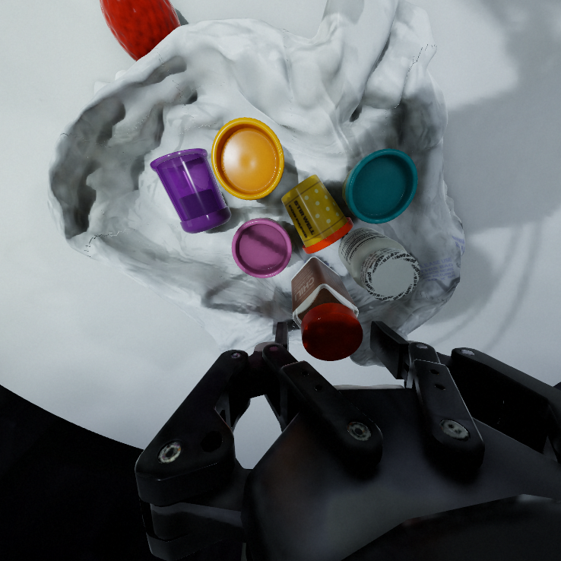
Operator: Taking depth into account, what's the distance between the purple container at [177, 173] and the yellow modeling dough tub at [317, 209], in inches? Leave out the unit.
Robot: 4.4
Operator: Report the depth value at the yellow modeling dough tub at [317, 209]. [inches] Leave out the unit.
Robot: 6.7
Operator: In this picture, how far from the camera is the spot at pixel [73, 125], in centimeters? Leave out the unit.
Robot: 13.0
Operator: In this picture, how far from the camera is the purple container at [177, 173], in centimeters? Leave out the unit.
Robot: 15.8
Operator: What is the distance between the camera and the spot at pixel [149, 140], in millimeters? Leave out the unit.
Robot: 168
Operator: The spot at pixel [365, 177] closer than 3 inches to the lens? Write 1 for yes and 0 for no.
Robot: 0
